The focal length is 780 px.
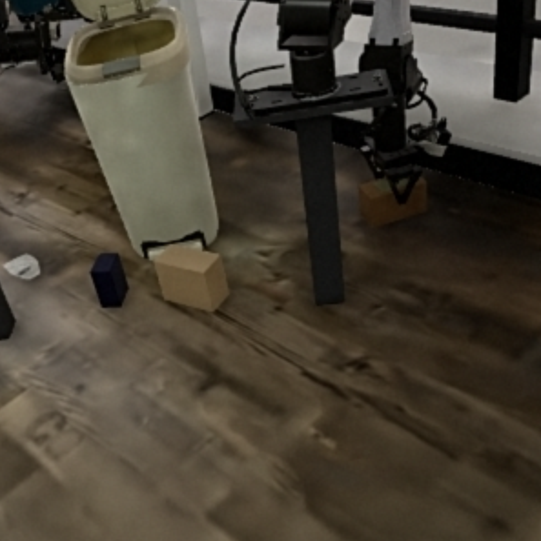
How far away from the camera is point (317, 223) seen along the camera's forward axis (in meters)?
1.27

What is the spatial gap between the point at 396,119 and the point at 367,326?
0.38 metres

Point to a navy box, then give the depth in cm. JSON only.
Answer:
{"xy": [110, 286], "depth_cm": 141.7}

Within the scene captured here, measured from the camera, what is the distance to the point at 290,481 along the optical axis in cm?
107.1

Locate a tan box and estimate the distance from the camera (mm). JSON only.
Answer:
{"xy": [192, 272], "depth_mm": 1358}

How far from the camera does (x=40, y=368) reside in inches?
52.37

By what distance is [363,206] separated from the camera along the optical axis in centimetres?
155.6

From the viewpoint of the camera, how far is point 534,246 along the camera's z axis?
4.703 feet

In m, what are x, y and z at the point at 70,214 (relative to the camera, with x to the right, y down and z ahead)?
(-0.462, -0.128, 1.758)

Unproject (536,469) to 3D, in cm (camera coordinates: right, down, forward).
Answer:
(34.2, 26.2, 104.8)

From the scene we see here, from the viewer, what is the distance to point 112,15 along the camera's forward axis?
149.8cm

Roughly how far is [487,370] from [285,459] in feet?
1.10

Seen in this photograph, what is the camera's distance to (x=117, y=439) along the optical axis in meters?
1.17

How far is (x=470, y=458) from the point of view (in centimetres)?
107.3
